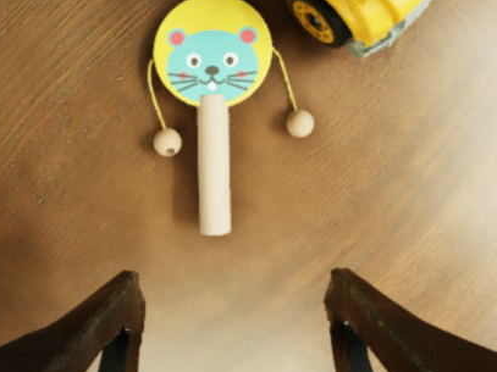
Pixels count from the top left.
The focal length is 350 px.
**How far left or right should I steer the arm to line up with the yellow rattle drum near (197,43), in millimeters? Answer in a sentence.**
Measured sideways from the fingers, the position of the yellow rattle drum near (197,43) is 15 millimeters to the left.

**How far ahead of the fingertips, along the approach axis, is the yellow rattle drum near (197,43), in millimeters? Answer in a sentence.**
The along-axis distance from the fingertips to the yellow rattle drum near (197,43) works out to 78 millimeters.

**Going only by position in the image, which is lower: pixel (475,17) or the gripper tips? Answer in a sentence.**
In the image, the gripper tips appear lower than pixel (475,17).

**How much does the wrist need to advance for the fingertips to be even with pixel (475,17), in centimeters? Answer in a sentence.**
Projected onto the approach axis, the distance from the fingertips to pixel (475,17) comes to 9.8 centimeters.

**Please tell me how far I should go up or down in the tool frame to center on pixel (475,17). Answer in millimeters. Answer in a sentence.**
For the arm to point straight at pixel (475,17), its up/down shift in the gripper frame is 81 millimeters up.

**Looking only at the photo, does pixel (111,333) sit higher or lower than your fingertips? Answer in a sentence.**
In the photo, pixel (111,333) appears lower than the fingertips.

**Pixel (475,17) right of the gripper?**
Yep

